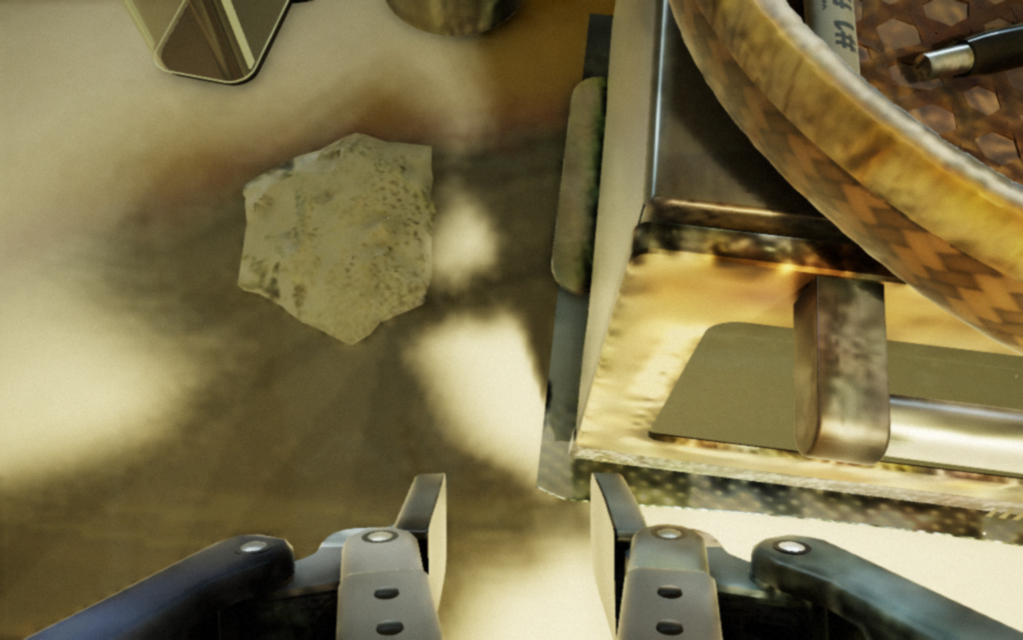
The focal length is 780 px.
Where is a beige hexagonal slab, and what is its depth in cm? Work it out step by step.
Position in the image: (376, 203)
Edges: (244, 232), (431, 243)
Span in the image = sqrt((431 - 244)^2 + (243 - 232)^2) = 187 px
True span ≈ 11.5 cm
Depth = focal length * true span / span in the image = 780 * 11.5 / 187 = 48.0 cm
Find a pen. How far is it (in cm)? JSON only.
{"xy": [952, 61], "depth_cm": 19.0}
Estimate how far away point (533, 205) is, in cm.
49.4
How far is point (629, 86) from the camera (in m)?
0.298
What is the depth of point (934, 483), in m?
0.346
